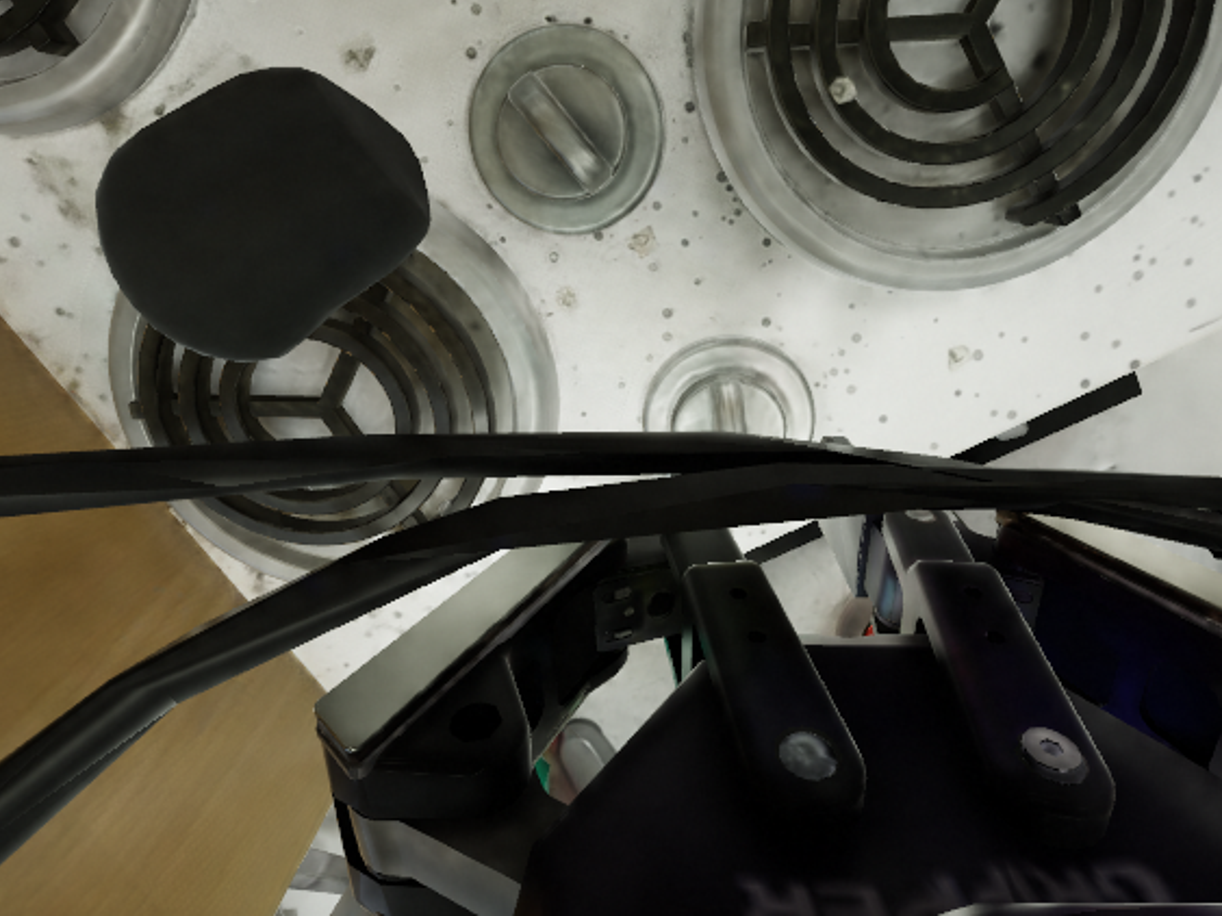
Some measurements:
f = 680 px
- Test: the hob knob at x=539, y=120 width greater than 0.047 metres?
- no
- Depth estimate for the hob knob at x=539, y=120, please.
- The hob knob at x=539, y=120 sits about 16.8 centimetres away.
